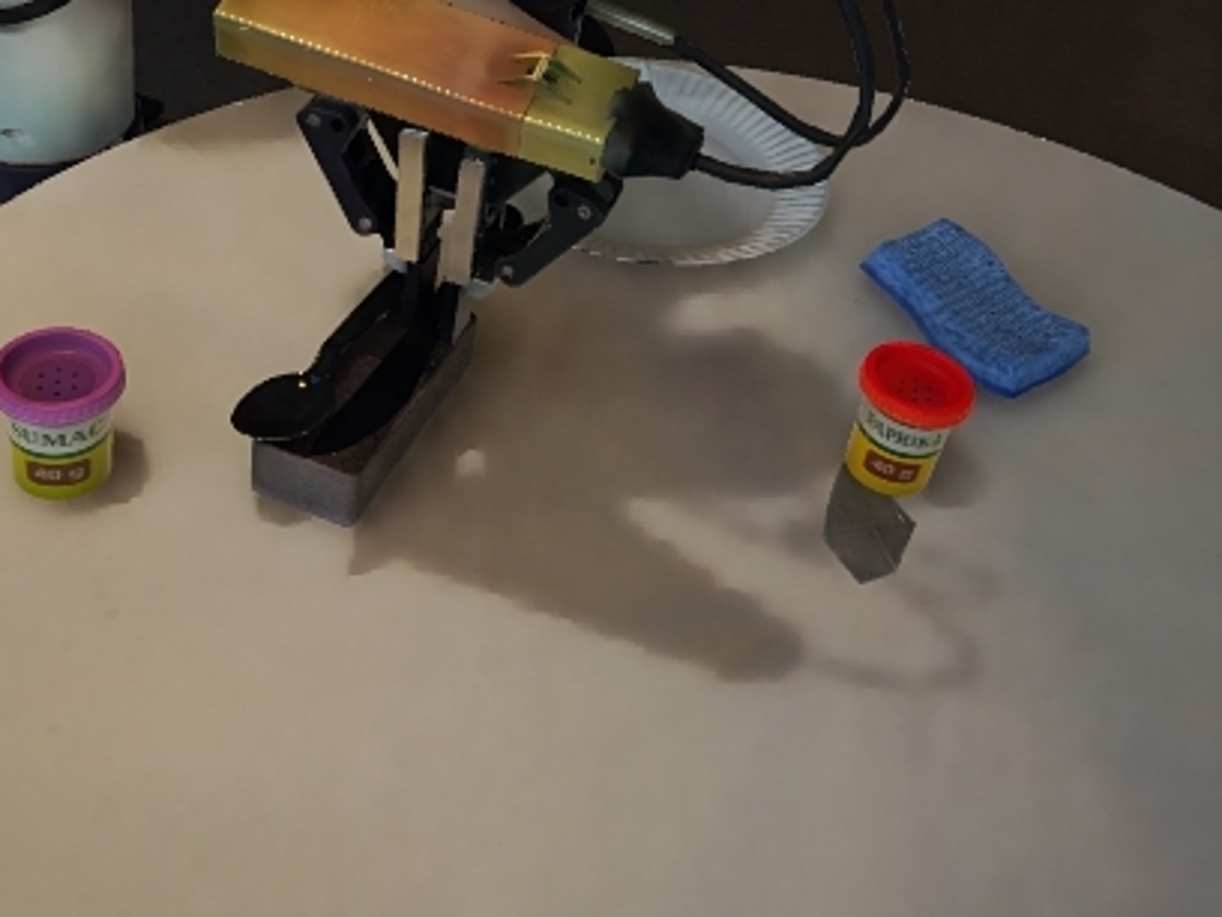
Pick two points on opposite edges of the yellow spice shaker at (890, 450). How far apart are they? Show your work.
Physical size ≈ 4.0 cm
Edges: (851, 434), (934, 469)
Apparent size = sqrt((934 - 851)^2 + (469 - 434)^2) = 90 px
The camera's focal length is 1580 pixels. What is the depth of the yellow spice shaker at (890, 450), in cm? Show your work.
Depth = focal length * physical size / apparent size = 1580 * 4.0 / 90 = 70.2 cm
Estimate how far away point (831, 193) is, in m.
0.926
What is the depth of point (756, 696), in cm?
61.4
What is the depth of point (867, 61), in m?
0.482
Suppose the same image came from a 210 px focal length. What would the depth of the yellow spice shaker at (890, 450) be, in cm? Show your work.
Depth = focal length * physical size / apparent size = 210 * 4.0 / 90 = 9.3 cm
